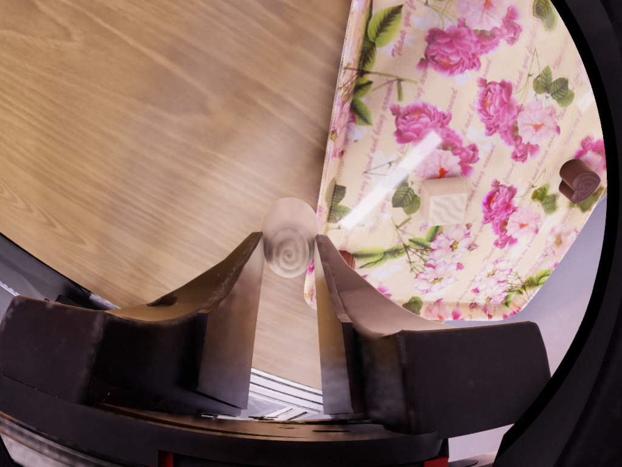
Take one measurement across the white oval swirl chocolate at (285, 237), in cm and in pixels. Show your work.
Physical size ≈ 2.6 cm
Edge pixels: (263, 242), (320, 231)
Size in the image = sqrt((320 - 263)^2 + (242 - 231)^2) = 58 px
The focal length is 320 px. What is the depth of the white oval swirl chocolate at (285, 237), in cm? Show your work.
Distance from the camera = focal length * physical size / size in the image = 320 * 2.6 / 58 = 14.3 cm
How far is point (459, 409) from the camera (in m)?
0.03
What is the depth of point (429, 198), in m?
0.18
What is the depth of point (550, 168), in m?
0.18
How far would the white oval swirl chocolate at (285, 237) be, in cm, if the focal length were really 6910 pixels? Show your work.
Distance from the camera = focal length * physical size / size in the image = 6910 * 2.6 / 58 = 309.8 cm
